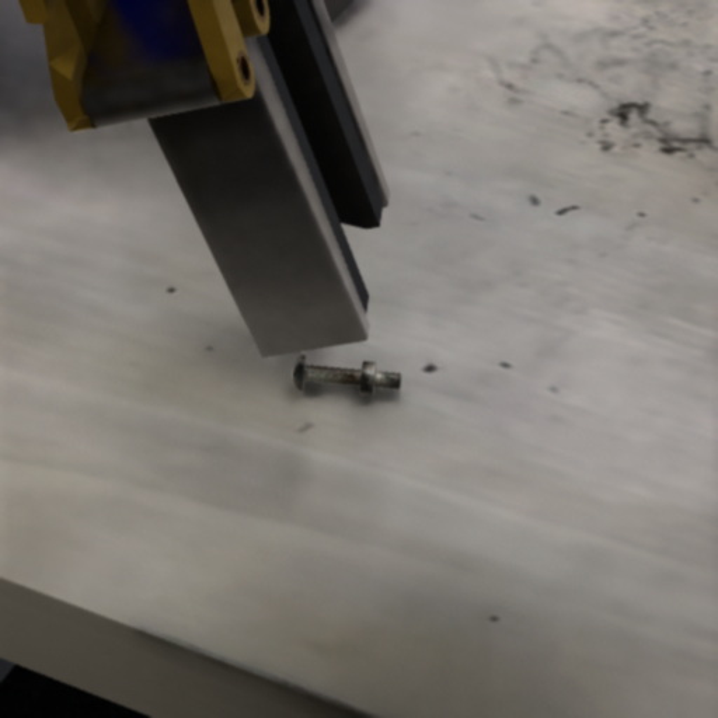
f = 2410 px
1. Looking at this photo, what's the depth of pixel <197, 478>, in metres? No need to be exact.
~0.47 m
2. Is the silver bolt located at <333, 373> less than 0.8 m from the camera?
yes
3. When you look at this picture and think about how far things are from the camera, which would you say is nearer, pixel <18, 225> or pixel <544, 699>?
pixel <544, 699>
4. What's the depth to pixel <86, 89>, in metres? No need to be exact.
~0.39 m
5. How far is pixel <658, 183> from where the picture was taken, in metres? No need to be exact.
~0.55 m
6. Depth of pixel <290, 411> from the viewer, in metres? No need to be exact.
~0.49 m
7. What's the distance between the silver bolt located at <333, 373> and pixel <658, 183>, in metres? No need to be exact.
~0.10 m
